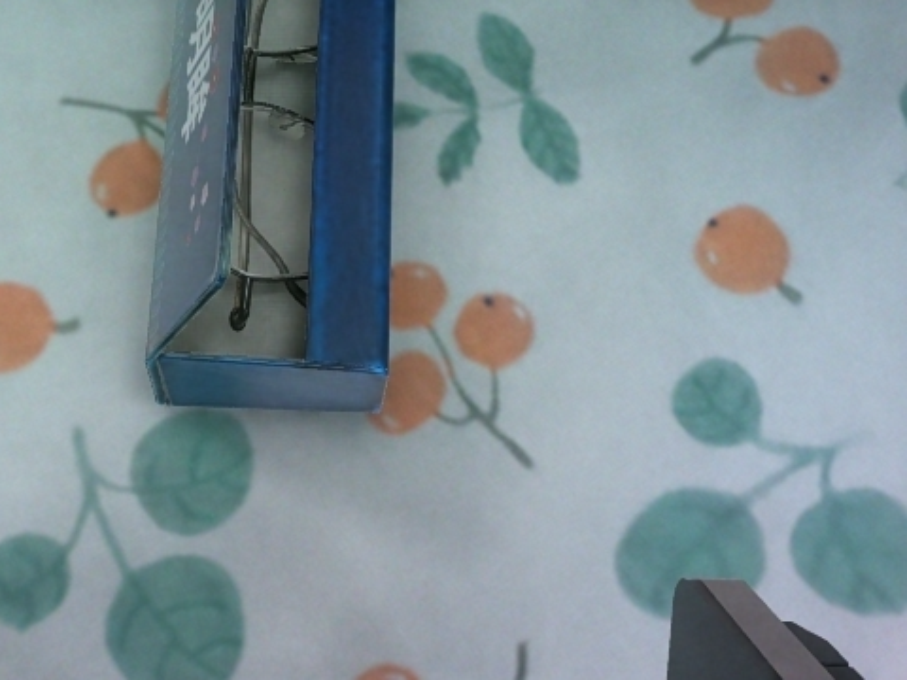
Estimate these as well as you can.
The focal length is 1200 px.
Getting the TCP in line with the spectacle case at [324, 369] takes 0.2 centimetres to the right and 0.6 centimetres up.
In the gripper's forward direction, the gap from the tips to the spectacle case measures 12.3 centimetres.
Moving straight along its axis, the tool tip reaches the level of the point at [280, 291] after 16.8 centimetres.
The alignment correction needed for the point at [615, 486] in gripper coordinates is 7.4 centimetres to the right and 2.8 centimetres down.
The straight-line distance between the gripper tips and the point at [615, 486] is 16.4 centimetres.
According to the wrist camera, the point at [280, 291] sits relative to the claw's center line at 1.7 centimetres up.
